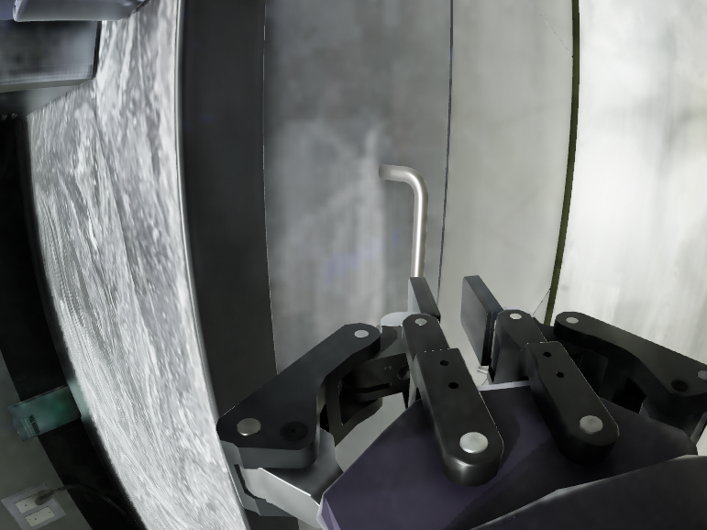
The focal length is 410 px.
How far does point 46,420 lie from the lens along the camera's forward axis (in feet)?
1.773

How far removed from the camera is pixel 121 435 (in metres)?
0.330

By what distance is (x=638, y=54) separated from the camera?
57.3 cm

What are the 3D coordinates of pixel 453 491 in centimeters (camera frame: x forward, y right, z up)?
(6.6, 1.8, -4.2)

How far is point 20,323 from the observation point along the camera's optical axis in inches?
20.57

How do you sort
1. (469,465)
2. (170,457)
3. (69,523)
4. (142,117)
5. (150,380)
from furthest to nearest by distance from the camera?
(69,523)
(170,457)
(150,380)
(142,117)
(469,465)

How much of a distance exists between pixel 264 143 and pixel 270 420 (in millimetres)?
108

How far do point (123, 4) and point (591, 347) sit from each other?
0.193 m

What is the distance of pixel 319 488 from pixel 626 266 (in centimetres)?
84.7

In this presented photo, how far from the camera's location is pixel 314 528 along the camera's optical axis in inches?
9.77

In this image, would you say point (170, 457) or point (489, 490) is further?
point (170, 457)

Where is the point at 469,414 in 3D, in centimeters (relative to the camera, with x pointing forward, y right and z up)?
(7.7, 2.3, -3.0)

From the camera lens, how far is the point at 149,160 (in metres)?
0.129

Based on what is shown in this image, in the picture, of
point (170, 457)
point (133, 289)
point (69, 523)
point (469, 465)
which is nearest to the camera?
point (469, 465)

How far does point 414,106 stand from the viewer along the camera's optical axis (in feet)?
0.759

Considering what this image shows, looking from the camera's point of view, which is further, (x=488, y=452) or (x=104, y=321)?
(x=104, y=321)

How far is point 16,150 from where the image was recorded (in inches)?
18.04

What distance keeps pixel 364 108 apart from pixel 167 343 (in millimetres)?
145

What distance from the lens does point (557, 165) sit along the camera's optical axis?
24.70 inches

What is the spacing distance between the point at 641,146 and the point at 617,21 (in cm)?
25.6

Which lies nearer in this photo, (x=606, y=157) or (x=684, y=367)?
(x=684, y=367)

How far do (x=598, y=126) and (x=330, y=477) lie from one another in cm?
83.1

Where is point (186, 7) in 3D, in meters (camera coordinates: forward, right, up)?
(0.101, -0.052, 0.078)
